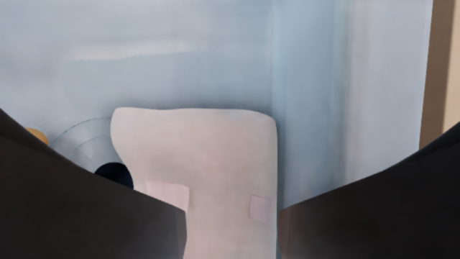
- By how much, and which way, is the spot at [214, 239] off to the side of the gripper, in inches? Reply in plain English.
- Just about 0.3 in to the left.
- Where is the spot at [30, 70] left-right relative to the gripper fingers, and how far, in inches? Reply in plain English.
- It's 3.2 in to the left.
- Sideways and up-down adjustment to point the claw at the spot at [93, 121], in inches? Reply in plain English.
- Shift it 2.4 in to the left and 1.0 in up.
